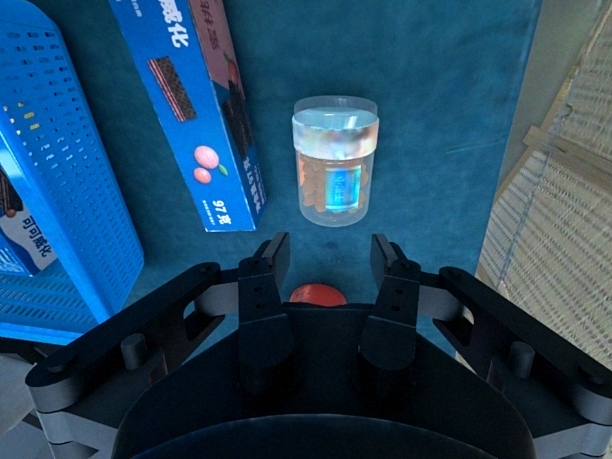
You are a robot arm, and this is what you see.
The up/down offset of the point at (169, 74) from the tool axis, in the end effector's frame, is 106 millimeters up.
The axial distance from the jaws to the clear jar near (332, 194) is 57 millimeters.
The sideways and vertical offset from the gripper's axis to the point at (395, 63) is 51 millimeters right and 123 millimeters up.
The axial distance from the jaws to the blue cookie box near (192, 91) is 53 millimeters.
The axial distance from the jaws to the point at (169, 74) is 51 millimeters.
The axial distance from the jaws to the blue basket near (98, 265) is 88 millimeters.
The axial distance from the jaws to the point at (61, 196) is 60 millimeters.
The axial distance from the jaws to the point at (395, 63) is 91 millimeters.
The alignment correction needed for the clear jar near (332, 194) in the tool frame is 1 millimeter right and 22 millimeters up.
